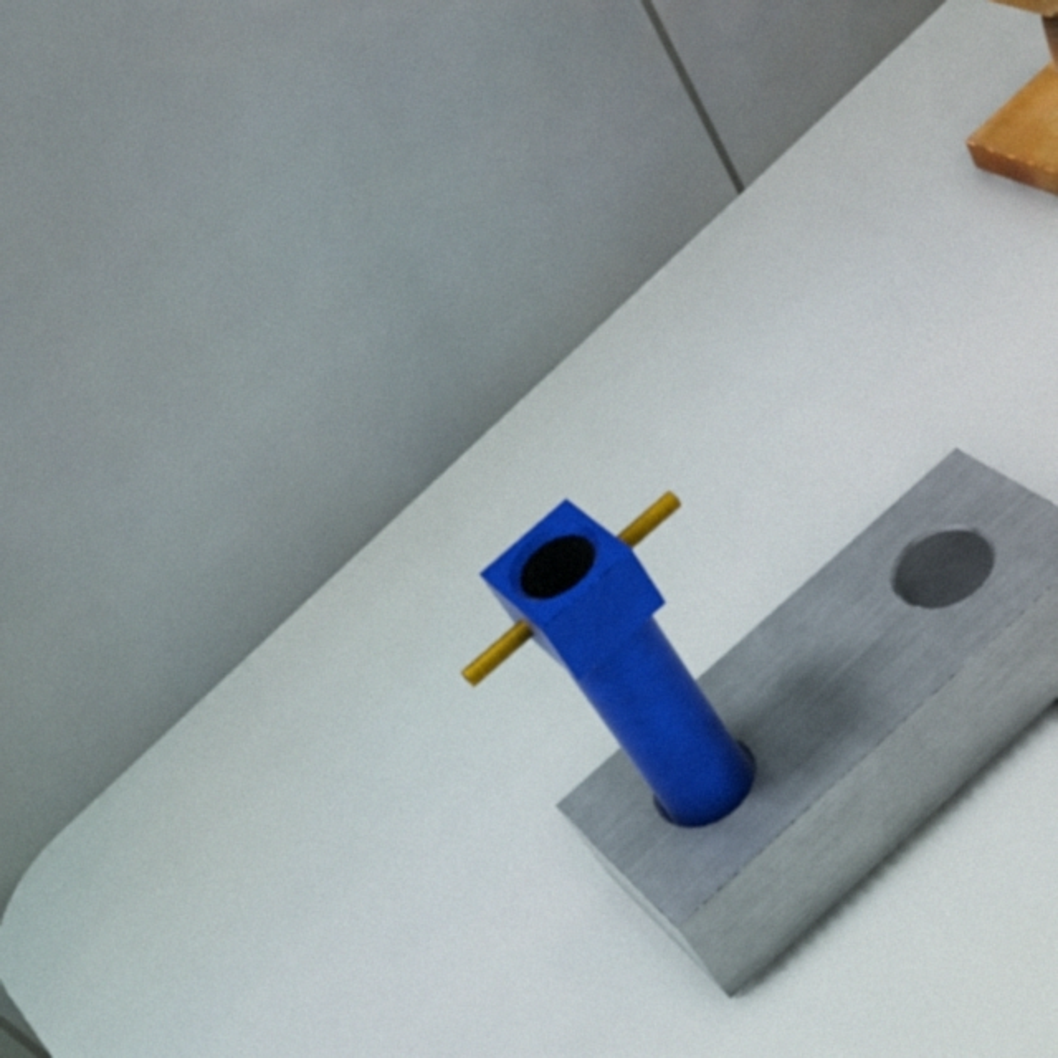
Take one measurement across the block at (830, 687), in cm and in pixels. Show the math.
Physical size ≈ 6.9 cm
Opposite edges: (766, 616), (937, 806)
Apparent size = √((937 - 766)² + (806 - 616)²) = 256 px
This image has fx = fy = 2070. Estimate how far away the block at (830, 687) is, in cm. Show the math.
Distance = focal length · physical size / apparent size = 2070 · 6.9 / 256 = 55.8 cm
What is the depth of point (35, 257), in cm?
62.5
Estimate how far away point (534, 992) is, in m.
0.562
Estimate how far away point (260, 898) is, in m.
0.635
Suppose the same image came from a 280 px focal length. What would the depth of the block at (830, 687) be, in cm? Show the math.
Distance = focal length · physical size / apparent size = 280 · 6.9 / 256 = 7.5 cm
